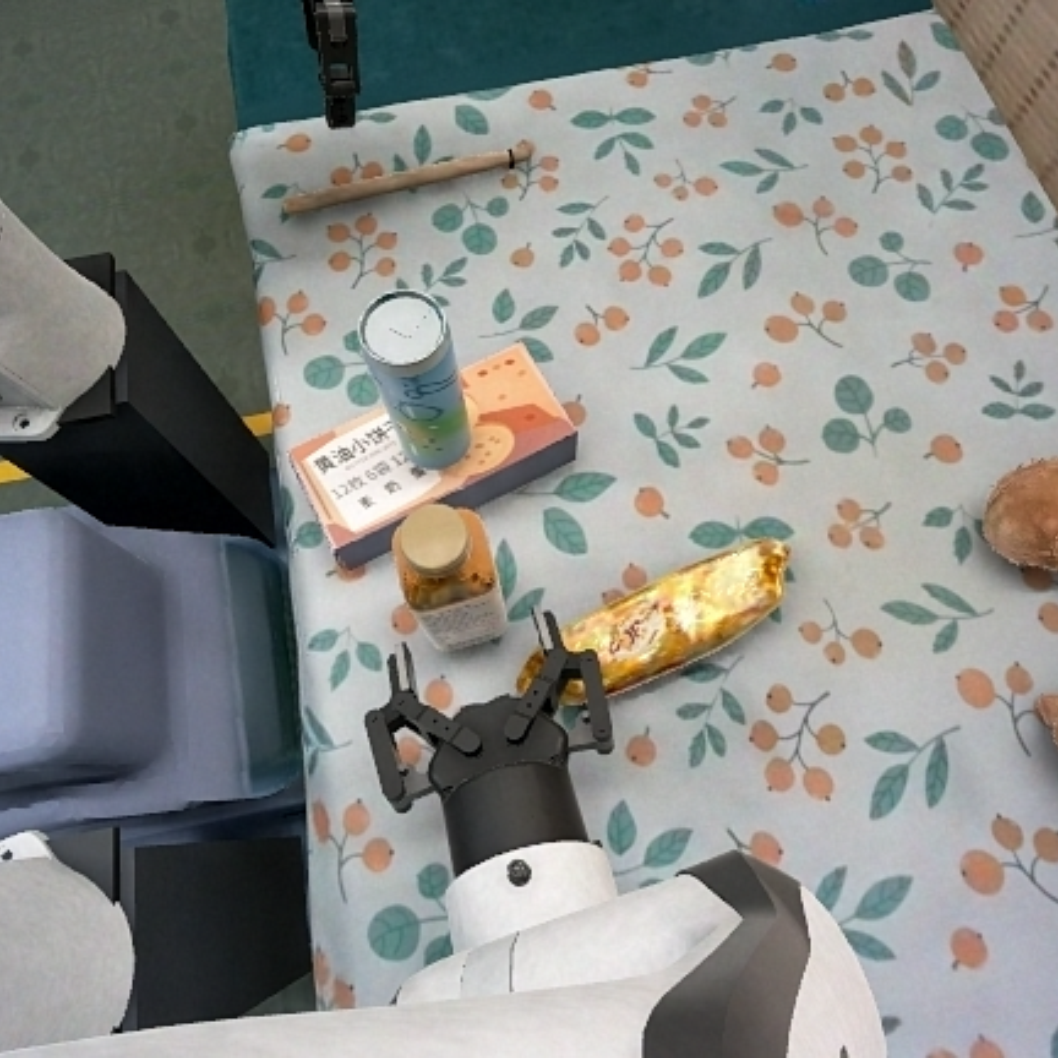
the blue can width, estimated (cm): 5.0
